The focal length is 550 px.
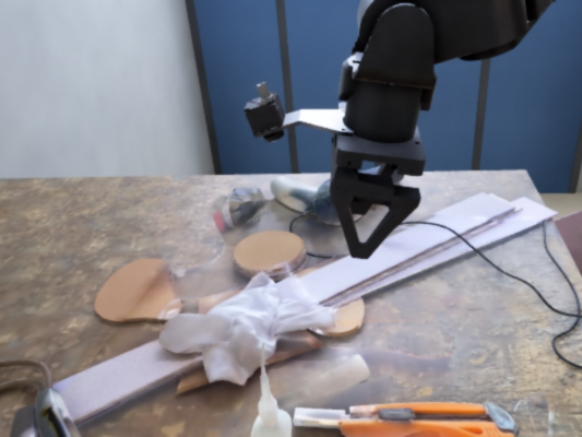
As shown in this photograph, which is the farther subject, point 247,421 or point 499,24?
point 247,421

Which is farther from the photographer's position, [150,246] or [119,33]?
[119,33]

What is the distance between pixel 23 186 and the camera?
1.001 m

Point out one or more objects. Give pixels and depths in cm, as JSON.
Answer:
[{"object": "white crumpled plastic bag", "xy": [258, 310], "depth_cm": 61.2}, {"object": "round tan disc", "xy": [250, 258], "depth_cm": 71.3}]

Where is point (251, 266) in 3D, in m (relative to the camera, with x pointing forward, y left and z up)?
(0.698, 0.050, -0.061)

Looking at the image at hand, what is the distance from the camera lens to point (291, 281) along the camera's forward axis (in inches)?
26.05

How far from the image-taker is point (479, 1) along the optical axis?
35.2 cm

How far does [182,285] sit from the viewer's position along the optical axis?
70.2cm

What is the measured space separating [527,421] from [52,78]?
4.822 feet

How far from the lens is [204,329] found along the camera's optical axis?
585 millimetres

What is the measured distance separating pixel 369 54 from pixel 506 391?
347 mm

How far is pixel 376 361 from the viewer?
1.845 ft

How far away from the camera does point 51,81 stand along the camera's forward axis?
1519 millimetres

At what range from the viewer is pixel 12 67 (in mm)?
1356

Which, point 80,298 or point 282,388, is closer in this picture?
point 282,388

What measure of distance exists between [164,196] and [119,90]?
114.4 centimetres

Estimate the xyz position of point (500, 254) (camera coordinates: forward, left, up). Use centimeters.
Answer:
(70.2, -27.2, -4.6)

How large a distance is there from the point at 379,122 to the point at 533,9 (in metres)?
0.135
